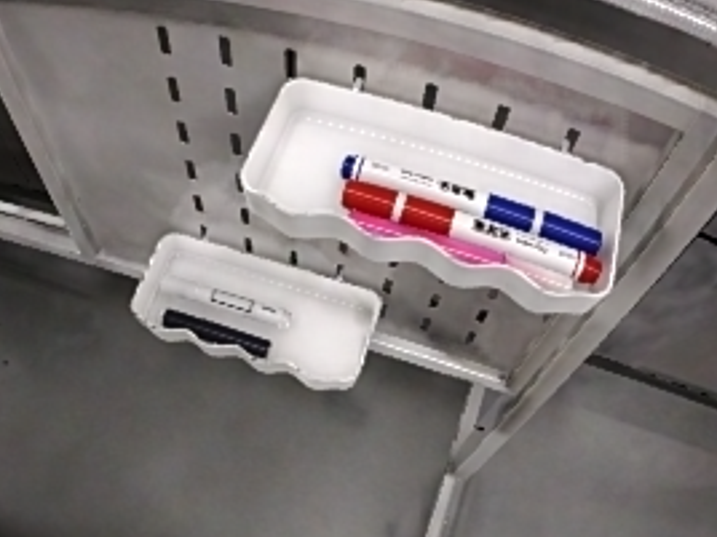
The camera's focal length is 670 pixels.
[request] Of the white marker seen at x=175, y=281 and the blue marker seen at x=362, y=166, which has the smaller depth?
[reply] the blue marker
[request] What depth does the camera see the red marker seen at x=557, y=260 at?
[reply] 0.341 meters
[request] i need the depth for the surface at x=375, y=1
[reply] 0.305 meters
[request] Could you estimate how far the white plastic tray seen at x=271, y=172 is from the camera?
[reply] 0.372 meters
[request] How far does the surface at x=616, y=351 lie from the point of view of this shot?
[reply] 0.992 meters
